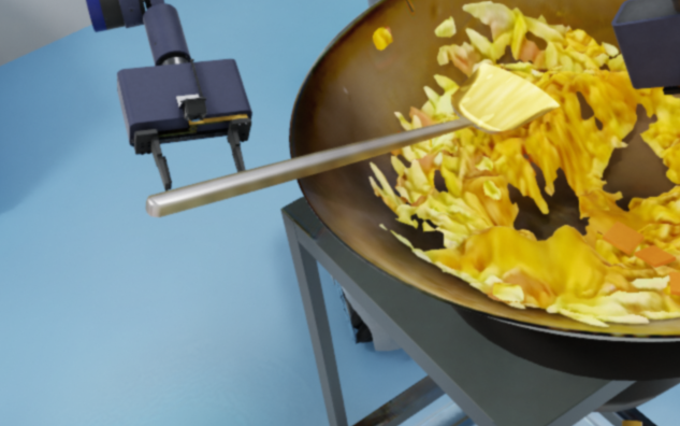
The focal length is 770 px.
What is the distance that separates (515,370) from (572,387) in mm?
57

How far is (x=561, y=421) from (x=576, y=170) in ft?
0.998

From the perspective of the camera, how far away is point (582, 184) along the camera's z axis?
920mm

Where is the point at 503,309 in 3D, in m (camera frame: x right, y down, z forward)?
(0.151, 0.090, 0.724)

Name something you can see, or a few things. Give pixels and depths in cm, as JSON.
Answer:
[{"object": "carrot slice", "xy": [677, 279], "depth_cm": 73.3}, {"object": "long handled wok spatula", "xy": [495, 110], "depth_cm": 93.6}, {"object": "large wok", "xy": [349, 74], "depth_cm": 93.0}, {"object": "grey wok stove", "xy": [501, 397], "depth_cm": 78.2}]

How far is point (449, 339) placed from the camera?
2.770 feet

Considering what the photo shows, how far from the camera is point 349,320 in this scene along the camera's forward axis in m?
1.620

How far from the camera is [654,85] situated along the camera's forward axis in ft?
2.798

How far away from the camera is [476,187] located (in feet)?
2.845

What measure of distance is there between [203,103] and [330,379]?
0.606 meters

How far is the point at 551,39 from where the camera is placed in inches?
39.92

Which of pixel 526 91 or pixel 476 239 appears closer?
pixel 476 239

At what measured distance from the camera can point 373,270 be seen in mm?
937

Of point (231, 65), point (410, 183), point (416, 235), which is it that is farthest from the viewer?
point (231, 65)

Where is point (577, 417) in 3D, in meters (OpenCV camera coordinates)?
(0.237, 0.206, 0.783)

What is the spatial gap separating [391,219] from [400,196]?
0.054 m

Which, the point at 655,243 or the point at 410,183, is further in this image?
the point at 410,183

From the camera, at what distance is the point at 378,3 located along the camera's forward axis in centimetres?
97.5
